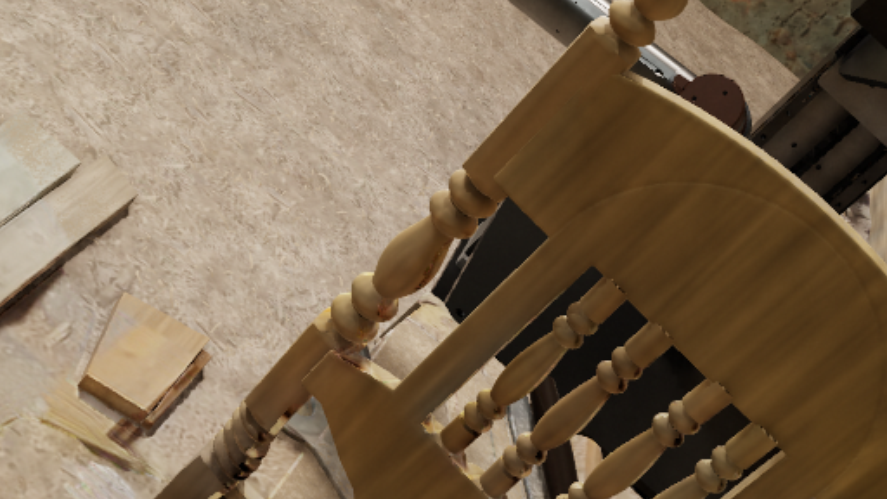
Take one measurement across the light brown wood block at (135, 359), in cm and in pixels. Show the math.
True span ~ 10.1 cm
Edges: (98, 339), (174, 381)
Apparent span = sqrt((174 - 98)**2 + (381 - 339)**2) = 87 px
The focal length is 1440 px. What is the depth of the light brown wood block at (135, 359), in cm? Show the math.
Distance = focal length * true span / apparent span = 1440 * 10.1 / 87 = 167.2 cm
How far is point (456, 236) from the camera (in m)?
0.962
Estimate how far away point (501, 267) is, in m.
1.610
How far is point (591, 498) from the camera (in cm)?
98.9
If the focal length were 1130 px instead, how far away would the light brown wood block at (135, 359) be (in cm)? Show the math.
Distance = focal length * true span / apparent span = 1130 * 10.1 / 87 = 131.2 cm
